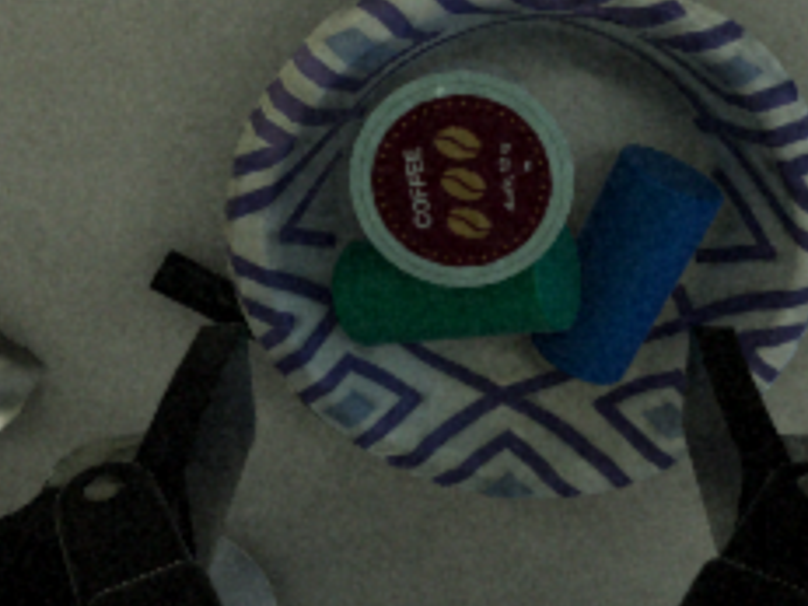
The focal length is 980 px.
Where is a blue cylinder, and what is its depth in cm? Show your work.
Location: (655, 208)
Edge pixels: (570, 377), (678, 161)
Span in the image = sqrt((678 - 570)^2 + (377 - 161)^2) = 241 px
Physical span ≈ 6.4 cm
Distance from the camera = focal length * physical span / span in the image = 980 * 6.4 / 241 = 26.0 cm
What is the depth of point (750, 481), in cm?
12.8
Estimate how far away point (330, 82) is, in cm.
22.6
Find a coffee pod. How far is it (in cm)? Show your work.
Location: (452, 218)
Edge pixels: (384, 101), (538, 255)
Span in the image = sqrt((538 - 384)^2 + (255 - 101)^2) = 218 px
Physical span ≈ 5.0 cm
Distance from the camera = focal length * physical span / span in the image = 980 * 5.0 / 218 = 22.5 cm
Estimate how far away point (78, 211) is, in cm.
27.8
